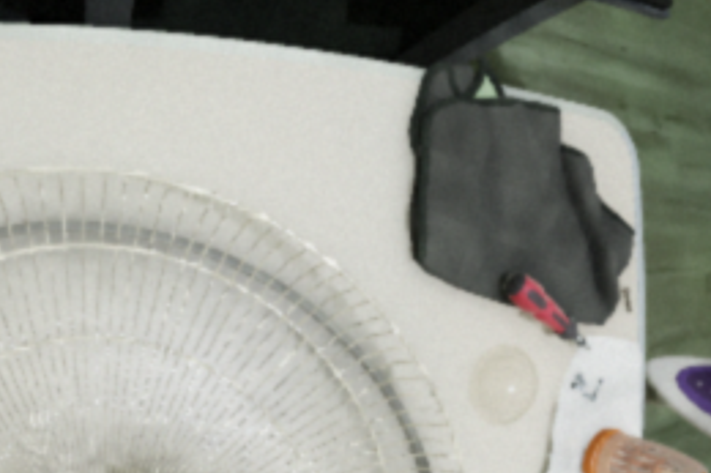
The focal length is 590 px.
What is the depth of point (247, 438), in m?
0.33
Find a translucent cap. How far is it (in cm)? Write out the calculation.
Location: (512, 386)
Edge pixels: (504, 345), (504, 426)
Size in pixels = 426 − 345 = 81 px
Physical size ≈ 5.7 cm
Depth = focal length × physical size / size in pixels = 590 × 5.7 / 81 = 41.5 cm
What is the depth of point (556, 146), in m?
0.45
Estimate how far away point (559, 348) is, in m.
0.46
